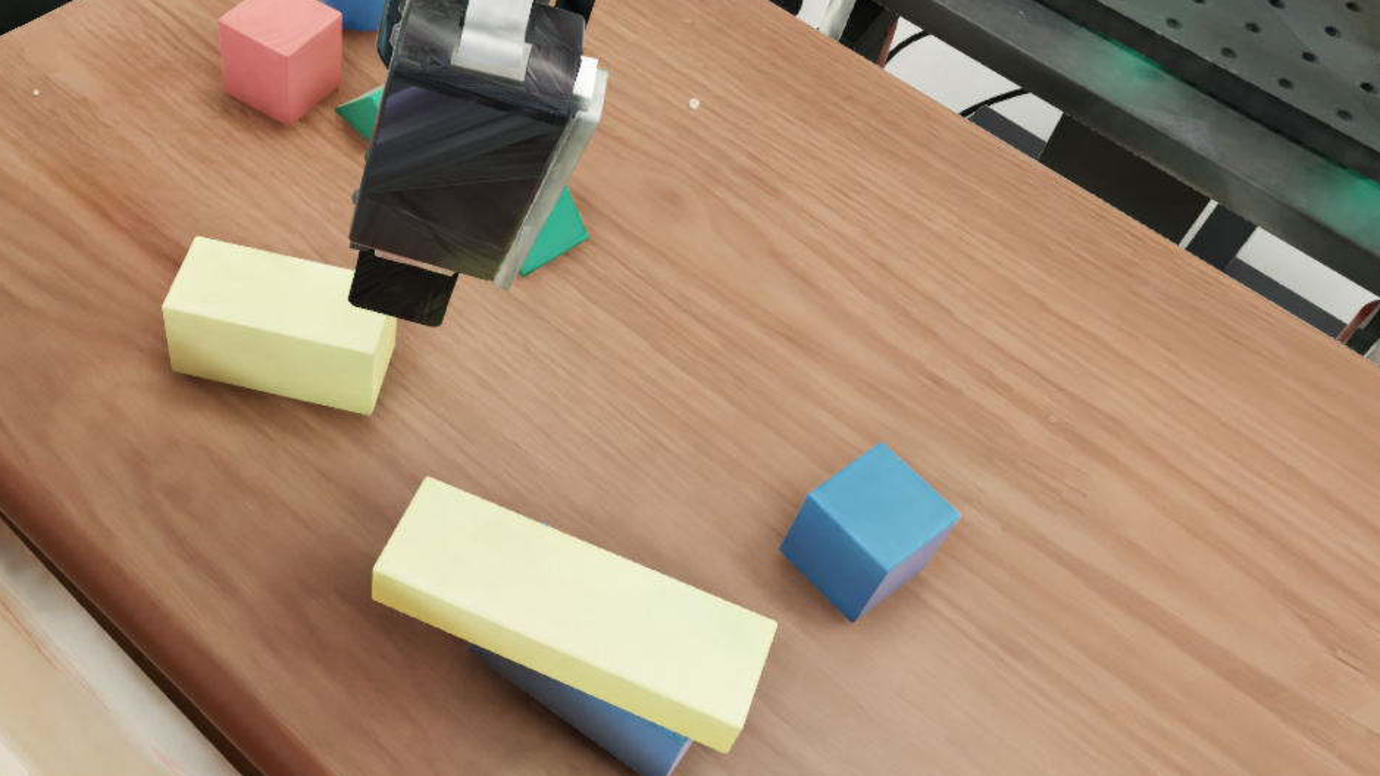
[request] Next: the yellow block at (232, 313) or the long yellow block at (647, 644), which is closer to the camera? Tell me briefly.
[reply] The long yellow block is closer.
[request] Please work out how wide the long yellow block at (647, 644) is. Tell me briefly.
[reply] 0.032 m
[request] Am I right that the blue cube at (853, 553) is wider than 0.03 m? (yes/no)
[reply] Yes
